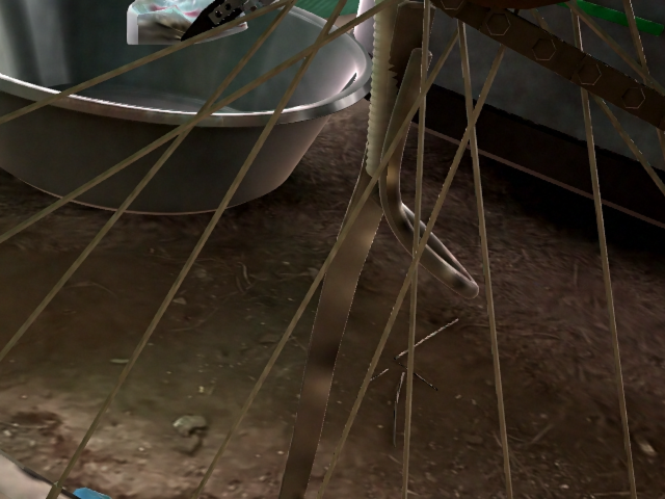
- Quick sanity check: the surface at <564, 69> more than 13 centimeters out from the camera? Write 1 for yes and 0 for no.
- 1
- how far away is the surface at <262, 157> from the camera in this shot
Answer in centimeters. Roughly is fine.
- 78 centimeters
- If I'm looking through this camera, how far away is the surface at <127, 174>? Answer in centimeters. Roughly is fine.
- 75 centimeters
